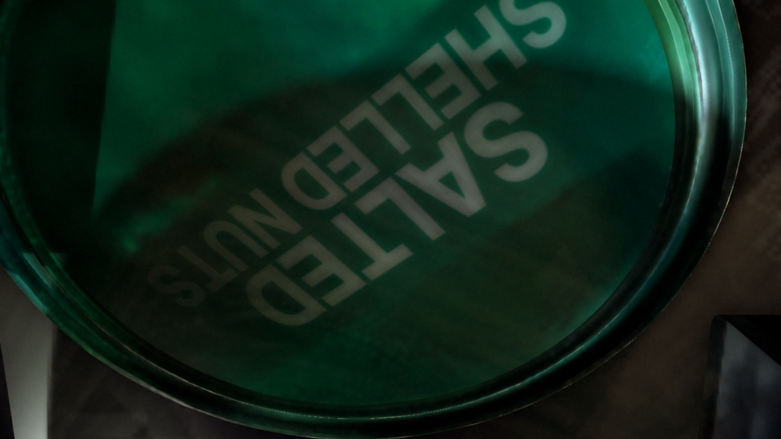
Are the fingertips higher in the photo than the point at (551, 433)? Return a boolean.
True
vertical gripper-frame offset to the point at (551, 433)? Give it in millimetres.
Down: 21 millimeters
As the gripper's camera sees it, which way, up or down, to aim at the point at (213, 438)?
Down
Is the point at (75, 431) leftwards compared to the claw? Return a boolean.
True
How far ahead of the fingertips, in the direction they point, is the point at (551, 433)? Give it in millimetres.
10 millimeters
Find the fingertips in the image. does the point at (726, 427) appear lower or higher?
Lower
